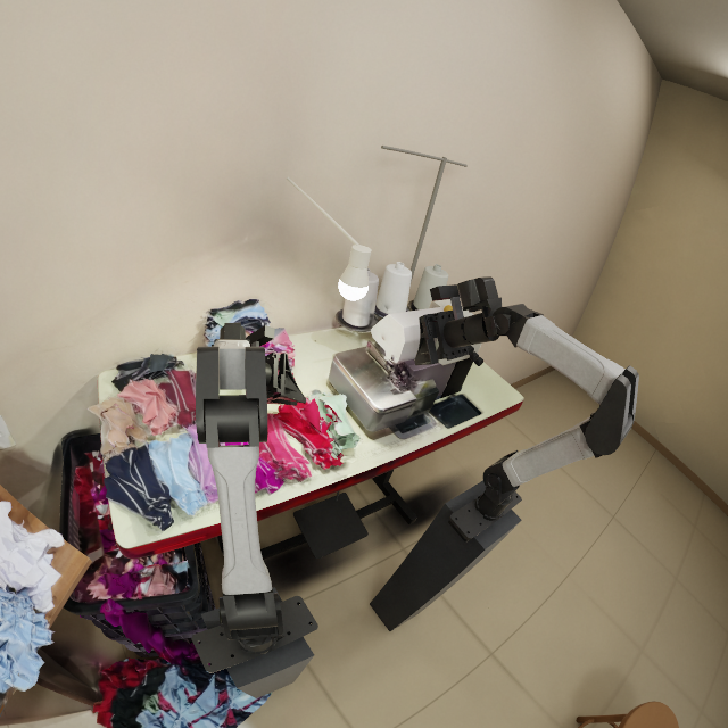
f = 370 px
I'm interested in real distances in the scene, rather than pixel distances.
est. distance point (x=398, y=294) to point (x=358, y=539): 39.4 inches.
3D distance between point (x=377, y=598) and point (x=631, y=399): 43.6 inches.
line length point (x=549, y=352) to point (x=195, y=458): 27.9 inches.
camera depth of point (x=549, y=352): 22.1 inches.
